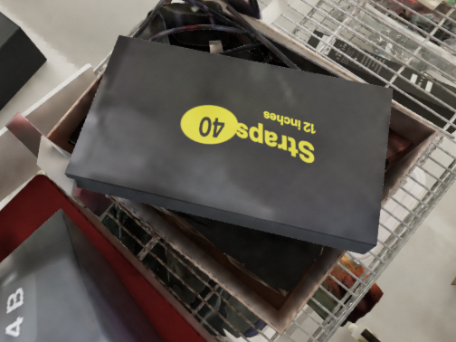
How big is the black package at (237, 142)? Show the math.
Physical size ≈ 26.4 cm
Edges: (87, 113), (384, 172)
Size in the image = sqrt((384 - 87)^2 + (172 - 113)^2) = 303 px
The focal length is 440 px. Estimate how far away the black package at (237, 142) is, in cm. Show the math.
Distance from the camera = focal length * physical size / size in the image = 440 * 26.4 / 303 = 38.3 cm
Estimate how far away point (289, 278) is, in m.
0.443
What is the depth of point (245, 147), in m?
0.384
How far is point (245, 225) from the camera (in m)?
0.384
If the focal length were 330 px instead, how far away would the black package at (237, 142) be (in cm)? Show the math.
Distance from the camera = focal length * physical size / size in the image = 330 * 26.4 / 303 = 28.8 cm
